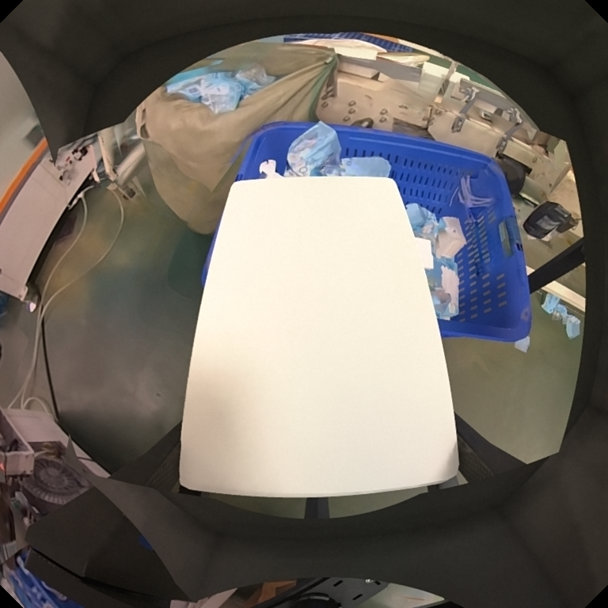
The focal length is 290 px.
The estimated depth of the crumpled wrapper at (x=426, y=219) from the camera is 0.793 m.
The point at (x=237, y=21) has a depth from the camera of 0.010 m.
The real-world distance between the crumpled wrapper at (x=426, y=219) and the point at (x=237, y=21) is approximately 0.903 m.
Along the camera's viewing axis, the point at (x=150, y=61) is 0.011 m out.
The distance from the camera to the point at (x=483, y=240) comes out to 0.660 m.
